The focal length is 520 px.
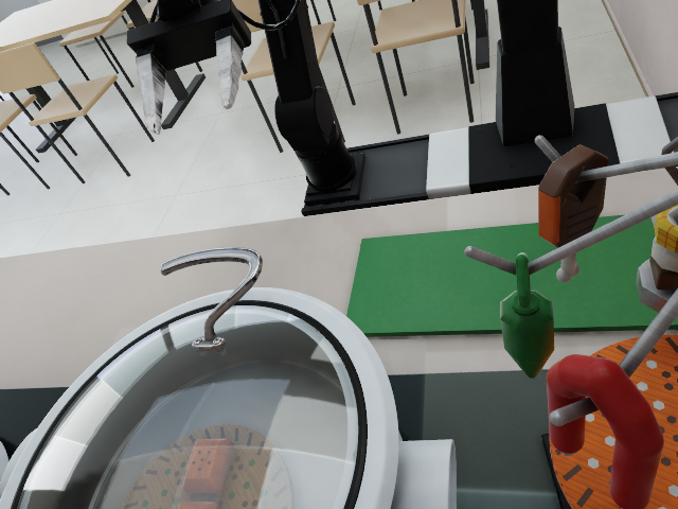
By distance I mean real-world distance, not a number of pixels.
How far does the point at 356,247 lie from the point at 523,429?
312mm

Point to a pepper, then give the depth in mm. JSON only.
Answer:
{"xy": [534, 337], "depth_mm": 245}

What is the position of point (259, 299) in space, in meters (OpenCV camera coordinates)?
(-0.076, 0.043, 0.492)

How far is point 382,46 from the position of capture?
7.294 ft

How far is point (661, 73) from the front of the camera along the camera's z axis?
1.96m

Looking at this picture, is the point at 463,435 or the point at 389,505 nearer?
the point at 389,505

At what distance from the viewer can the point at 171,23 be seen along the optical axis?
48.7 centimetres

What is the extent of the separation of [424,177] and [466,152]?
3.03 inches

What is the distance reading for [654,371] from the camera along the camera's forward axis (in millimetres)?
350

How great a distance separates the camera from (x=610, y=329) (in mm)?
493

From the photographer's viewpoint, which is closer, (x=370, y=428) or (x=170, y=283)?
(x=370, y=428)

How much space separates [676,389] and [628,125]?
0.53m

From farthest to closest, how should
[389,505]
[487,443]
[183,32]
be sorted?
1. [183,32]
2. [487,443]
3. [389,505]

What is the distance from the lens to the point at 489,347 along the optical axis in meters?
0.52

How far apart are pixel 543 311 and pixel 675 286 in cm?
13.3

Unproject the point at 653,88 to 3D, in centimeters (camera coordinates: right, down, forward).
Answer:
(126.0, -66.5, 208.3)

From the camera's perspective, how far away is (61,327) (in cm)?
75.4

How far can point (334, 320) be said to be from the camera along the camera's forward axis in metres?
0.45
